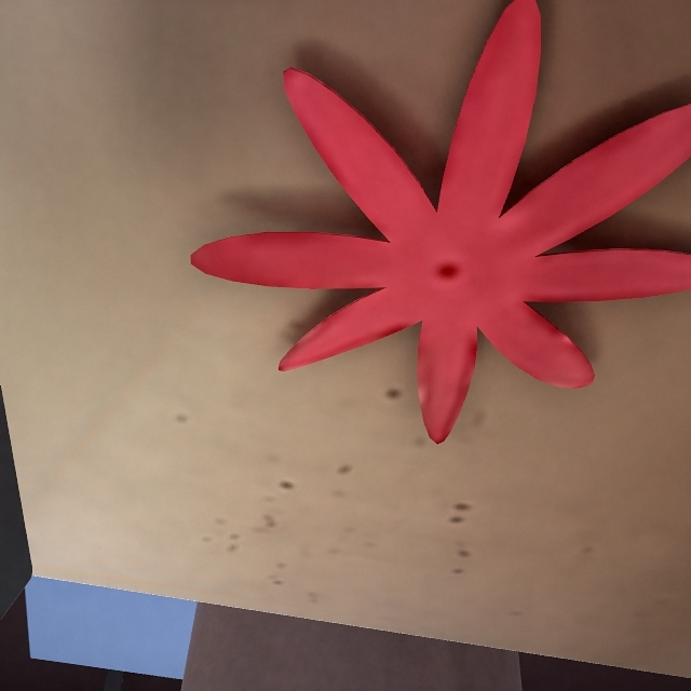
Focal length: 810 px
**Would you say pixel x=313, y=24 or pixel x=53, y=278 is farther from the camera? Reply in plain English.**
Pixel x=53, y=278 is the more distant one.

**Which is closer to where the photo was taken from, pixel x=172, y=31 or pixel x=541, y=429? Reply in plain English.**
Pixel x=172, y=31 is closer.

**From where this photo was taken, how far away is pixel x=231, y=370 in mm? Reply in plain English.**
I'd estimate 134 mm.

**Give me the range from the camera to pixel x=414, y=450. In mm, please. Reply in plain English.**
147 mm.

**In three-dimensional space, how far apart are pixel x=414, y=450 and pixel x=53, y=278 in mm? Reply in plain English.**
Straight line: 69 mm.

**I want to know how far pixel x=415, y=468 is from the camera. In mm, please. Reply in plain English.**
That's 151 mm.

